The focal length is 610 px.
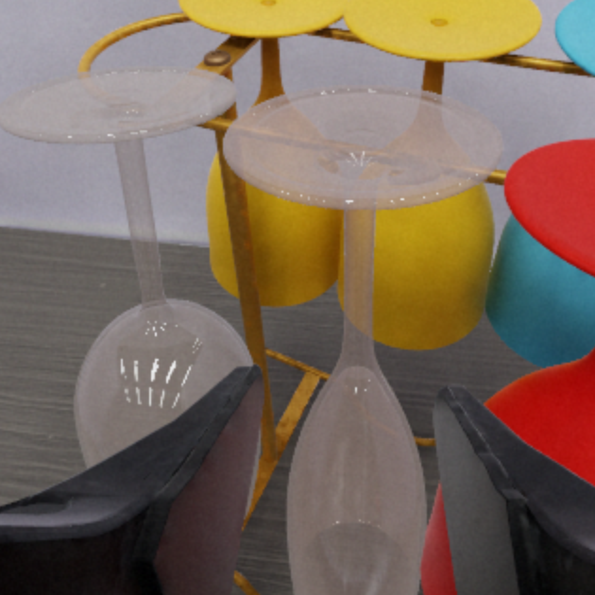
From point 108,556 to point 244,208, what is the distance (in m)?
0.213

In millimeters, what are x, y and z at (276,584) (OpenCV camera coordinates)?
(-12, 176, 425)

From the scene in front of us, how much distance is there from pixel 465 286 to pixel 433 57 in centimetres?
12.7

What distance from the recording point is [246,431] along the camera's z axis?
0.439 feet

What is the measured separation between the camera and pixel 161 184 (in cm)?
65.0

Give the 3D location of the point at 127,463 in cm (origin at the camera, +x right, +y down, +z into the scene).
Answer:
(-2.4, 2.3, 9.4)

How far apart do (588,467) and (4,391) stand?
48.3 centimetres

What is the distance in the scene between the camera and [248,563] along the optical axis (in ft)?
1.424

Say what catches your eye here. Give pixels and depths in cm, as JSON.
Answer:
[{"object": "clear wine glass", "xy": [367, 459], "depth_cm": 20.9}]

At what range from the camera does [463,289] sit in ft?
0.976

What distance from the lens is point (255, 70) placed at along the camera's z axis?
0.539 metres

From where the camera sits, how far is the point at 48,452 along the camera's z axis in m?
0.495

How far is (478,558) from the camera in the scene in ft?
0.349

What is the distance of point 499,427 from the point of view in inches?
4.50
